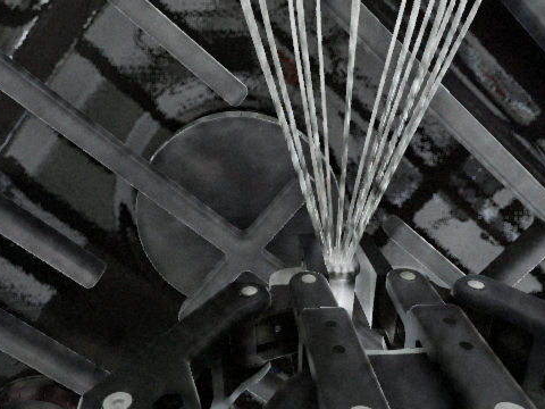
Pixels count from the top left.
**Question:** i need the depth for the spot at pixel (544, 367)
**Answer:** About 4.1 inches

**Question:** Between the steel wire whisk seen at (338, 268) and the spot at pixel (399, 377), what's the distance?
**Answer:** About 2.5 inches

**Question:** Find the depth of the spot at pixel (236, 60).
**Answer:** About 8.5 inches

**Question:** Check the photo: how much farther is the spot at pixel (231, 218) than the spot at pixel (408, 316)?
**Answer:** About 4.1 inches

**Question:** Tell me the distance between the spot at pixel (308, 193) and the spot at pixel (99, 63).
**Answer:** About 5.6 inches

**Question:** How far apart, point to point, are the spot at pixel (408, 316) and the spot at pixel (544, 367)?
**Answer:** About 1.4 inches

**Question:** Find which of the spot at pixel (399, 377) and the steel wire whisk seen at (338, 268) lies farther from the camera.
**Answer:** The steel wire whisk seen at (338, 268)

